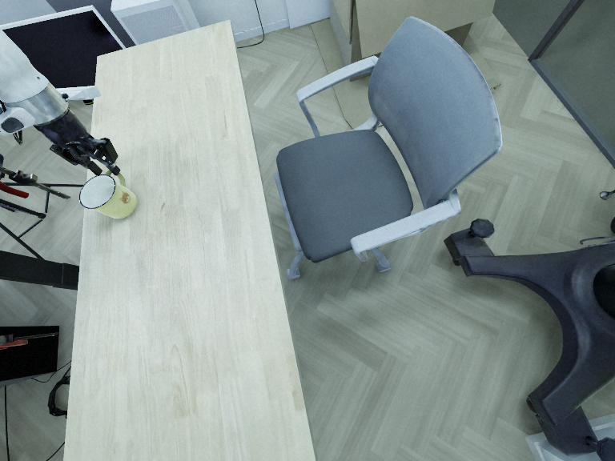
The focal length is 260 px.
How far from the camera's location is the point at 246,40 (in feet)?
6.346

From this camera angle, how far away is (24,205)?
5.433 feet

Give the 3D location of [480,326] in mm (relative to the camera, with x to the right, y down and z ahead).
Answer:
(762, 421, 1142)

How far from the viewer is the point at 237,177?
2.358 feet

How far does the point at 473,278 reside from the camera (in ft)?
3.972

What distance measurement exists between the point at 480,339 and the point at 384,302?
419 millimetres

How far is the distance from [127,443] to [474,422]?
119.3 cm

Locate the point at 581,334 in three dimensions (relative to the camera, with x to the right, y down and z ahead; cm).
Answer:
(93.6, 35.4, 88.7)

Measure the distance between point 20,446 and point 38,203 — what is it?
1.306 metres

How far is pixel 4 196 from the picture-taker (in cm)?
169.9

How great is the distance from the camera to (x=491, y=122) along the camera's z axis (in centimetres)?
54.0

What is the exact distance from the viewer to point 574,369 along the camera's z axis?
0.863 metres

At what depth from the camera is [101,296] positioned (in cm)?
64.7

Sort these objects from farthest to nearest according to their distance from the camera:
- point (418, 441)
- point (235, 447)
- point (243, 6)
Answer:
point (243, 6) > point (418, 441) > point (235, 447)

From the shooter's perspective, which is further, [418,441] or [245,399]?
[418,441]

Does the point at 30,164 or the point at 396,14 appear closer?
the point at 396,14

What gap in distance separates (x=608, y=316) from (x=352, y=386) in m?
0.930

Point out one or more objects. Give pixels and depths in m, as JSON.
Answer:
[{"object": "grey office chair", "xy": [350, 177], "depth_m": 0.944}, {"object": "yellow mug", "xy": [102, 200], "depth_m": 0.706}]
